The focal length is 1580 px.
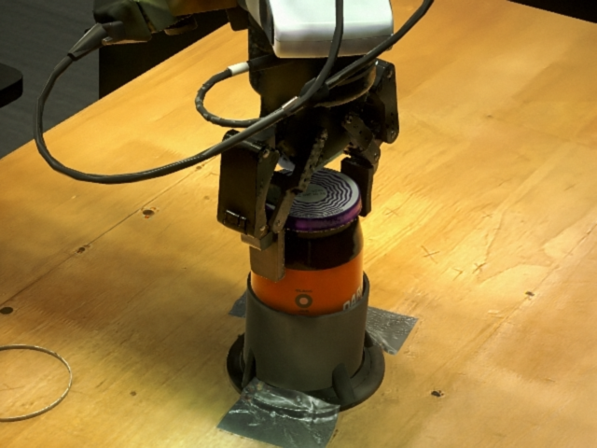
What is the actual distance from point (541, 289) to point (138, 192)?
0.328 m

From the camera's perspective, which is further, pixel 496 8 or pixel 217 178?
pixel 496 8

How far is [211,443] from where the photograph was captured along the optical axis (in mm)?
986

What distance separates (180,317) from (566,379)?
0.881ft

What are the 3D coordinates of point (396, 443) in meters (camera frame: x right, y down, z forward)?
(0.062, 0.138, 0.988)

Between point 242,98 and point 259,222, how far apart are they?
48.0 centimetres

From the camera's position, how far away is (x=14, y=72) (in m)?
1.455

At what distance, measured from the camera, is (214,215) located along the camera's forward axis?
3.991ft

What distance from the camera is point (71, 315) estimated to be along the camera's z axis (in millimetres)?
1101

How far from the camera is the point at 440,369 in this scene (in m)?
1.054

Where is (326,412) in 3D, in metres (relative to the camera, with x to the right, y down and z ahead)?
(0.018, 0.120, 1.007)

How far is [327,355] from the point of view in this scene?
1004 millimetres

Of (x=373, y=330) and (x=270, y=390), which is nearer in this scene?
(x=270, y=390)

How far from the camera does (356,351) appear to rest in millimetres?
1023

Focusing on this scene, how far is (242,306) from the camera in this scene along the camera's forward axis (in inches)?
43.80

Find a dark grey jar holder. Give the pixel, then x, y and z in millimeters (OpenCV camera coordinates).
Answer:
[278, 388], at (-13, 106, 1016)

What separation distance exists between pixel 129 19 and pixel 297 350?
0.243 metres

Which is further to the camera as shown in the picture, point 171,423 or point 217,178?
point 217,178
